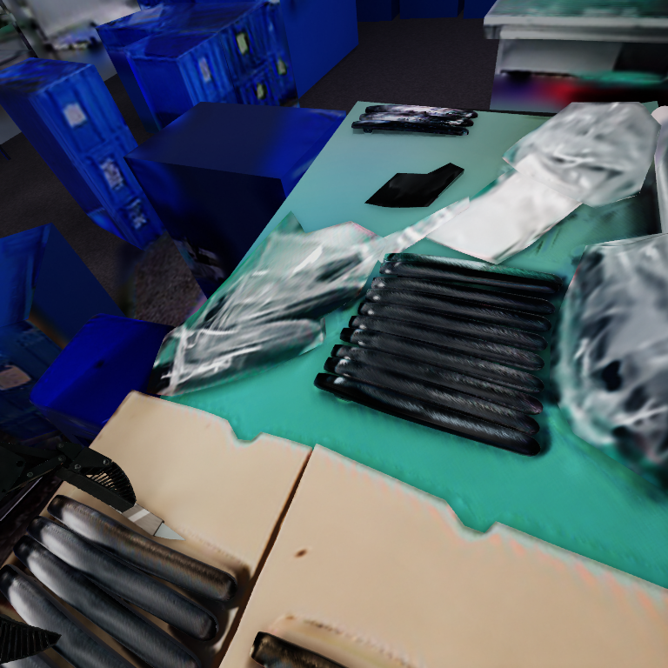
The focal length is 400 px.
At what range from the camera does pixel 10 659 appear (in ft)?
0.925

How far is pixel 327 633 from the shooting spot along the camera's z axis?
339 millimetres

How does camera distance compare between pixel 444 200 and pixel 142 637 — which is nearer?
pixel 142 637

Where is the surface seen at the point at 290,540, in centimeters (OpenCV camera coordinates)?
(-4.2, 19.9, 38.7)

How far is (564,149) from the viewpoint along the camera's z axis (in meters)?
0.597

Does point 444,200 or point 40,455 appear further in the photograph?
point 444,200

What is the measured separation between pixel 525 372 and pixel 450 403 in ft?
0.317

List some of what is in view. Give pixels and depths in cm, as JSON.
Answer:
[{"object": "silver craft knife", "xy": [142, 513], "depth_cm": 42.1}]

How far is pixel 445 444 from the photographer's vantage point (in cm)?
42.8

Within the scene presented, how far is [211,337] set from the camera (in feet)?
1.758

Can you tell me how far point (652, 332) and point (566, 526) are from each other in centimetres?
22.6

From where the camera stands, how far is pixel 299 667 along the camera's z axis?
313mm

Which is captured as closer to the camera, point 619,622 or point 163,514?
point 619,622

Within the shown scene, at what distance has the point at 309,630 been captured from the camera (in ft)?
1.123

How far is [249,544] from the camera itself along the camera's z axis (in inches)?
15.44

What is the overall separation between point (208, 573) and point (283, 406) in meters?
0.184

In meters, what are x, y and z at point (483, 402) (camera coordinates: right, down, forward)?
(0.162, 0.074, 0.438)

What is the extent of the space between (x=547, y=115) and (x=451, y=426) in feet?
2.388
